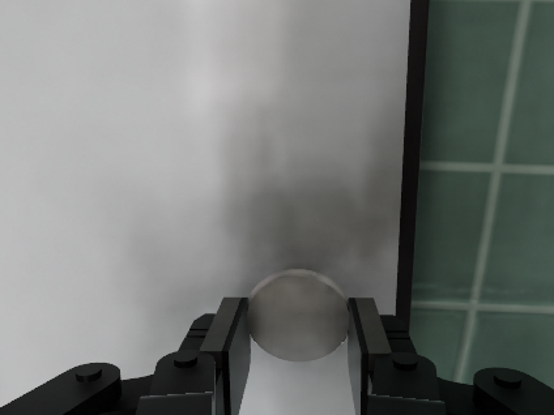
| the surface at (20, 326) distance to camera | 18.7cm |
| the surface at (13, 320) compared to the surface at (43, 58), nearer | the surface at (43, 58) |
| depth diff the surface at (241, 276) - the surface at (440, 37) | 2.7cm |
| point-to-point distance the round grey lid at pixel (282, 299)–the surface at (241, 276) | 2.8cm |
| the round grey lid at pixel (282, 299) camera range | 15.0cm |
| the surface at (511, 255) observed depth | 17.1cm |
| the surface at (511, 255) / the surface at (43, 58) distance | 14.8cm |
